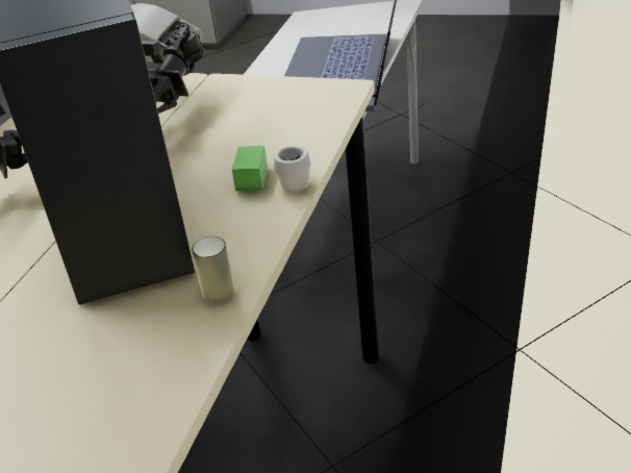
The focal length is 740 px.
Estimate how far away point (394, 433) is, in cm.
178.2
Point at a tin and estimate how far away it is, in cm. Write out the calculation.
Position in the image: (216, 259)
Edge pixels: (206, 236), (219, 302)
Span in the image = sqrt((219 - 206)^2 + (302 - 236)^2) = 67 px
Real span: about 9.9 cm
Depth = focal length * real span / span in the image = 740 * 9.9 / 67 = 109.3 cm
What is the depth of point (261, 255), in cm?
117.1
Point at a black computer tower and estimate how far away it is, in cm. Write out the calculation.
Position in the image: (101, 227)
Edge pixels: (20, 139), (155, 101)
Span in the image = sqrt((155 - 20)^2 + (139 - 101)^2) = 140 px
Real span: about 18.4 cm
Depth = focal length * real span / span in the image = 740 * 18.4 / 140 = 97.3 cm
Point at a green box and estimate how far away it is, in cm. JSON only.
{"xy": [251, 173], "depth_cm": 130.9}
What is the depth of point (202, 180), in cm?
138.4
